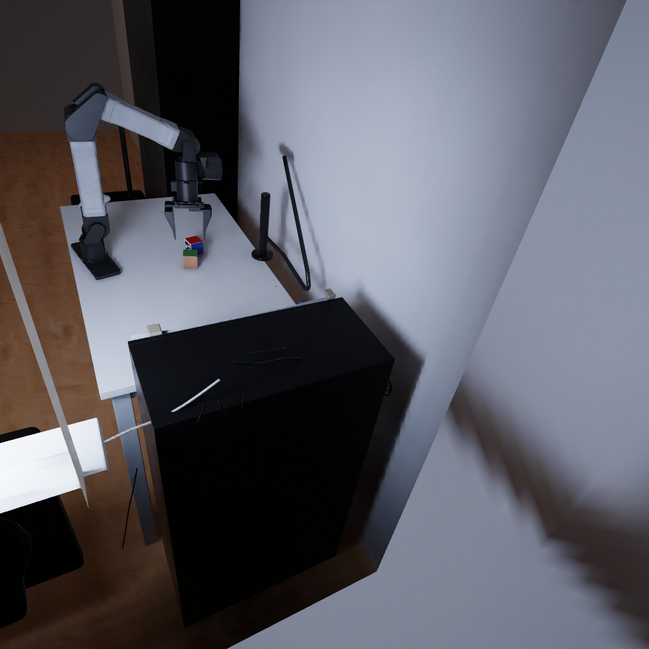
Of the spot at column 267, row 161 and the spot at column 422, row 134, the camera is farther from the spot at column 267, row 161.
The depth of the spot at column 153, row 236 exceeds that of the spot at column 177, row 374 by 63 cm.
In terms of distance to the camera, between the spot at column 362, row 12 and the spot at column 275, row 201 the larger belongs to the spot at column 275, row 201.
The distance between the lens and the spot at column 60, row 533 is 99 cm.
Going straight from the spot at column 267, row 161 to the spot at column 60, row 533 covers 120 cm.
